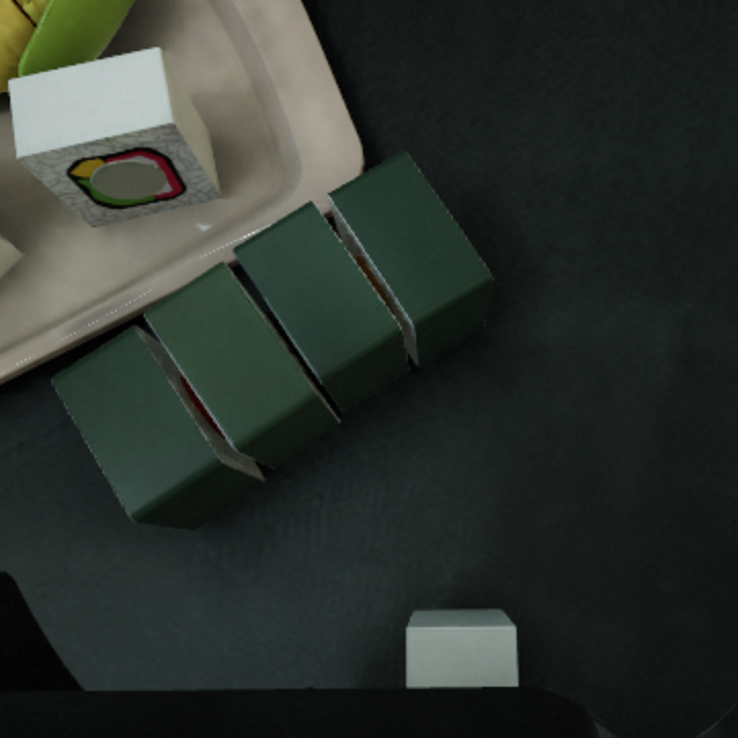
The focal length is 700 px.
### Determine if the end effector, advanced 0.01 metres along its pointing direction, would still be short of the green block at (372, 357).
Yes

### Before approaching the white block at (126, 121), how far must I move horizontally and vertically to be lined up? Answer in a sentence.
Centering the claw on the white block at (126, 121) means moving it 0.07 metres to the left and 0.11 metres up.

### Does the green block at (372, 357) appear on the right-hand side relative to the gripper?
No

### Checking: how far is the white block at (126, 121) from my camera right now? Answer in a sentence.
Seen from the camera, the white block at (126, 121) lies at a depth of 0.16 metres.

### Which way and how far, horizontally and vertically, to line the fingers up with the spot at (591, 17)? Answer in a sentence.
The planar move that aligns the end effector with the spot at (591, 17) is 0.05 metres to the right and 0.14 metres up.

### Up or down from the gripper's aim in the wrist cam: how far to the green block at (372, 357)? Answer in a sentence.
In the wrist camera image, the vertical offset of the green block at (372, 357) from the gripper's pointing line is 0.07 metres up.

